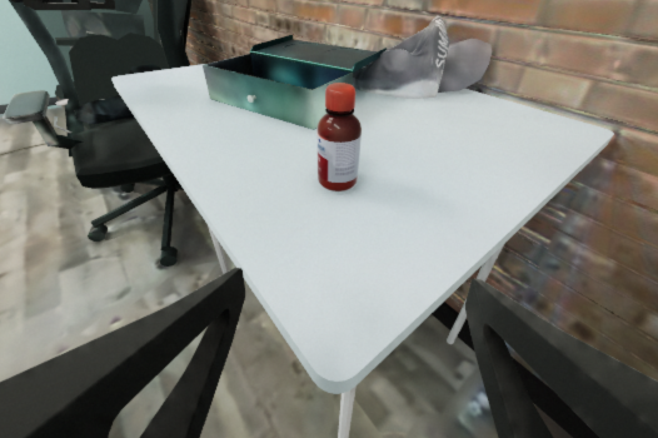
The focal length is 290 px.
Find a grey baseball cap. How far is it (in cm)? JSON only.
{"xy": [430, 54], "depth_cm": 54.5}
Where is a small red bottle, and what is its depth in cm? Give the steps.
Location: (335, 165)
Opposite edges: (339, 111), (339, 191)
Apparent size = 191 - 111 = 80 px
Physical size ~ 8.7 cm
Depth = focal length * physical size / apparent size = 290 * 8.7 / 80 = 31.5 cm
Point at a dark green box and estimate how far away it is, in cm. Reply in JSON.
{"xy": [290, 69], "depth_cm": 57.1}
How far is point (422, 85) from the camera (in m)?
0.575
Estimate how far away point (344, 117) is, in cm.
29.0
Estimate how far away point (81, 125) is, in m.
1.186
